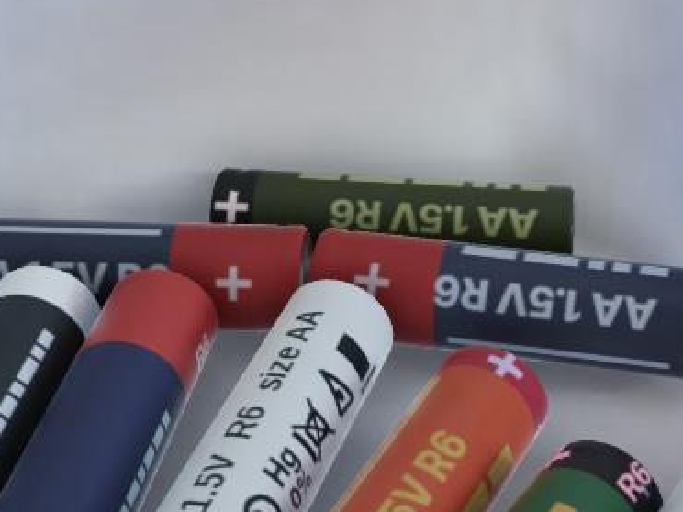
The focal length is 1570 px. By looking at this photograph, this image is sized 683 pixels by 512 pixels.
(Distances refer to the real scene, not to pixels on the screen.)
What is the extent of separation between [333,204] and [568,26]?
0.136ft

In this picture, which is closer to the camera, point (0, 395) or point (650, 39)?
point (0, 395)

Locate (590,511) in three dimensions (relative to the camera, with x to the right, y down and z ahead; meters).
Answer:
(0.025, 0.026, 0.159)

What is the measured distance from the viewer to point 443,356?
0.206m

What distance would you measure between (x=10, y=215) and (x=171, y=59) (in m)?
0.031

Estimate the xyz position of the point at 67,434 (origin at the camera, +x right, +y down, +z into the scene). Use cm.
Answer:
(-2.9, 1.9, 17.2)

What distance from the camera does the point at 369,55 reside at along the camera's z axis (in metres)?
0.218

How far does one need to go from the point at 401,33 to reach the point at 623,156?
3.6cm

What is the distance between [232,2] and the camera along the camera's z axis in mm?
212

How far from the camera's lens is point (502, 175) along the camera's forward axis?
0.228 metres

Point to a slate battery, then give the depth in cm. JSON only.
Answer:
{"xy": [436, 274], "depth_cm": 19.7}

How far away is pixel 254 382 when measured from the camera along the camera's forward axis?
17.9cm

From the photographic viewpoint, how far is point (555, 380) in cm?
20.1

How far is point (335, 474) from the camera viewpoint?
0.188 m

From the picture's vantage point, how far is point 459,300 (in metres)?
0.196

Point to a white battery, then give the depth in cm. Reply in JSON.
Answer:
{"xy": [296, 377], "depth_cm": 17.9}

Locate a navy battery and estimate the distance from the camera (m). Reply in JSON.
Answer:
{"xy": [90, 434], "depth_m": 0.173}
